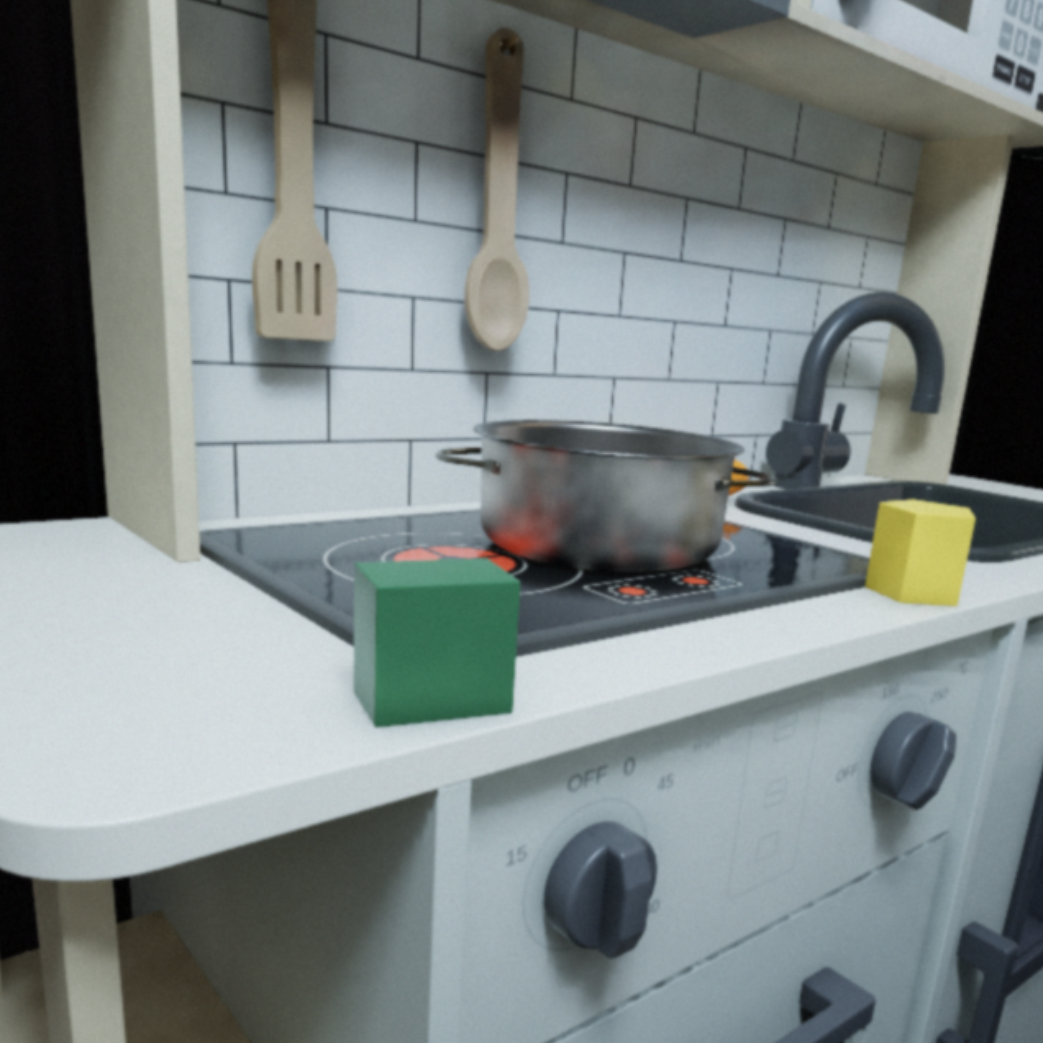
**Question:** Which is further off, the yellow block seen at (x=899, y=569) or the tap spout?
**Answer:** The tap spout is the farther one.

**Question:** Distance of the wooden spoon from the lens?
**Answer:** Maybe 49.7 cm.

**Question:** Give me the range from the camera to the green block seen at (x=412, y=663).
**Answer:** Somewhere near 24.2 cm.

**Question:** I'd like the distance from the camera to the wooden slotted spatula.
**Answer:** About 43.4 cm from the camera.

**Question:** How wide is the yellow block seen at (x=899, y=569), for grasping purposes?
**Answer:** Roughly 3.9 cm.

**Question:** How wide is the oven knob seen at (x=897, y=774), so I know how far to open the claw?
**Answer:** It's about 3.2 cm across.

